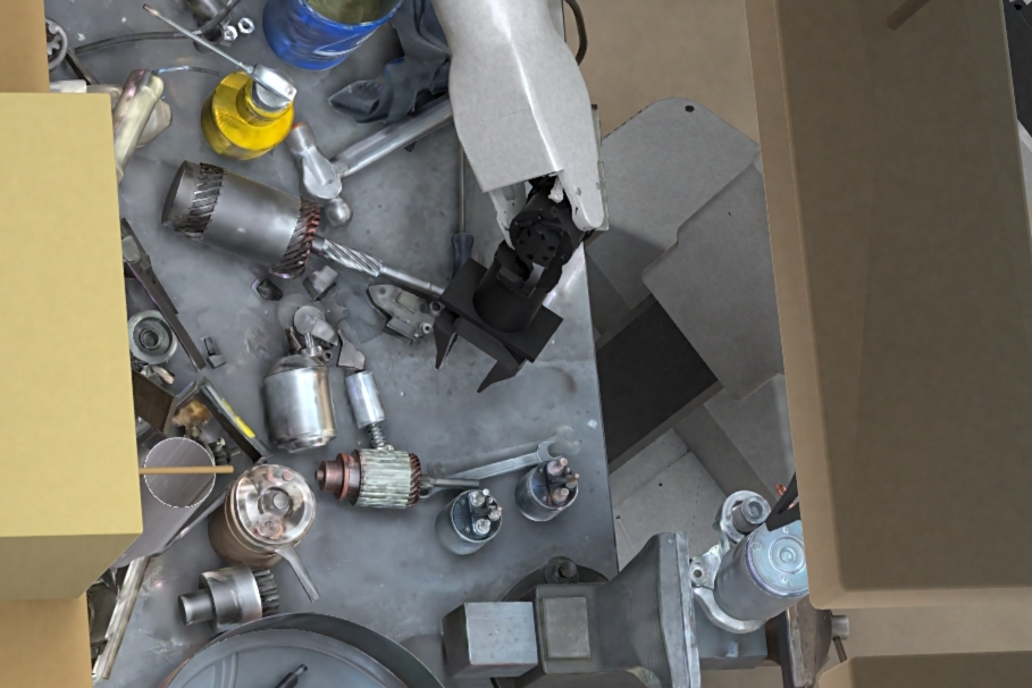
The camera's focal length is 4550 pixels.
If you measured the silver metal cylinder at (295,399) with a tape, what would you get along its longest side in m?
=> approximately 0.12 m
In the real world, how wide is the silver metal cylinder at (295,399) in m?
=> approximately 0.06 m
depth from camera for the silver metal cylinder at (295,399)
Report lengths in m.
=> approximately 4.19 m
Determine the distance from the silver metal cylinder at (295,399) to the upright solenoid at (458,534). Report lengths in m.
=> approximately 0.20 m
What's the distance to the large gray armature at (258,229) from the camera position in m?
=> approximately 4.21 m
